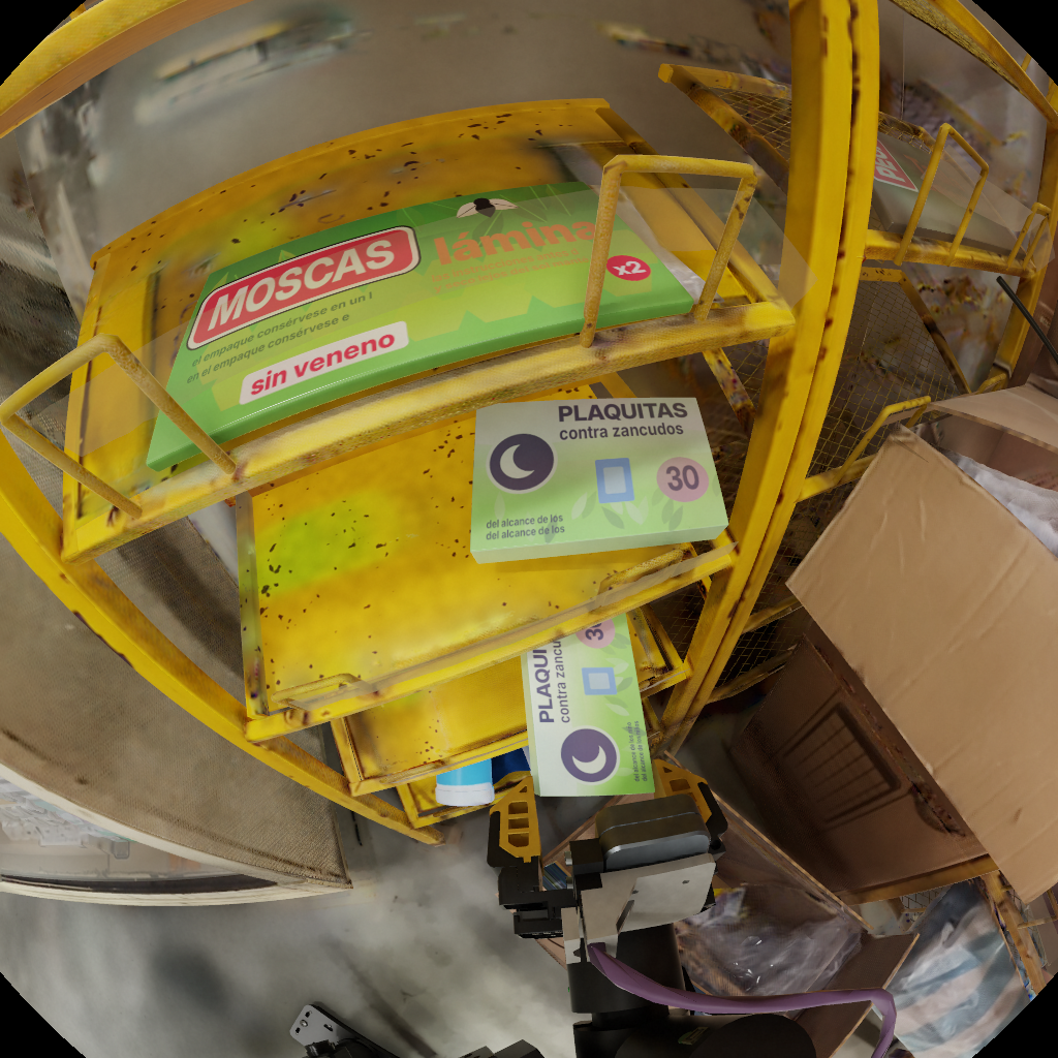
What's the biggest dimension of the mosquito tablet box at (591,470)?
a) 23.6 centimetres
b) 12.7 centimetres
b

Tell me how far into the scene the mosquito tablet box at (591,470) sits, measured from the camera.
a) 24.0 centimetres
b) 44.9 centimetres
a

